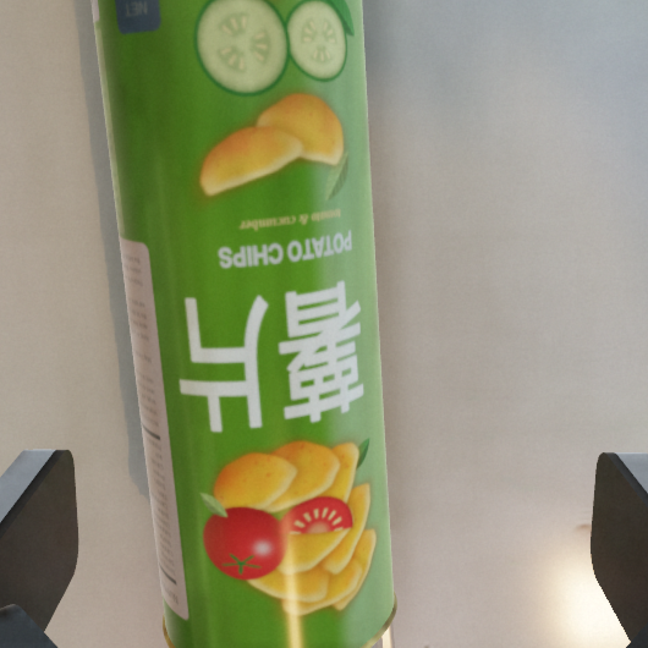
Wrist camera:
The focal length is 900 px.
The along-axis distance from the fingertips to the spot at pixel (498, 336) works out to 5.1 inches.
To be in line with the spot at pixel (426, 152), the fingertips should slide 1.1 inches right.
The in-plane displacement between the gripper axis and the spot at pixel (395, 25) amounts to 0.7 inches right and 3.3 inches up.
